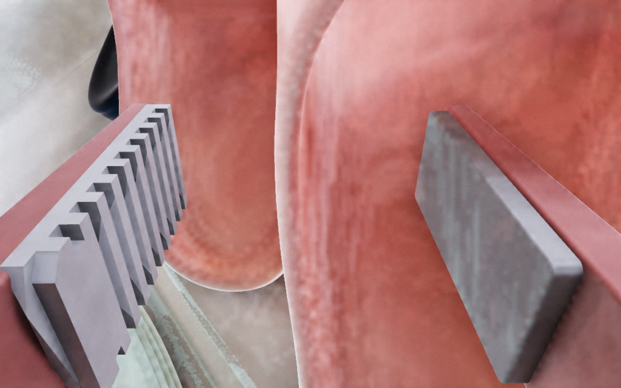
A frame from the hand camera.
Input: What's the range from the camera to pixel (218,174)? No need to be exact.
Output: Maybe 6 inches.
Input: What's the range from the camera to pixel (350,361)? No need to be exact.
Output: Maybe 4 inches.
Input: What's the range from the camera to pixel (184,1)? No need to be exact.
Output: Maybe 7 inches.
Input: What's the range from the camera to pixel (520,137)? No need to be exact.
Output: Maybe 4 inches.
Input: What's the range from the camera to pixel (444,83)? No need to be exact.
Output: Maybe 4 inches.
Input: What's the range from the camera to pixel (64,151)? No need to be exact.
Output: Maybe 10 inches.
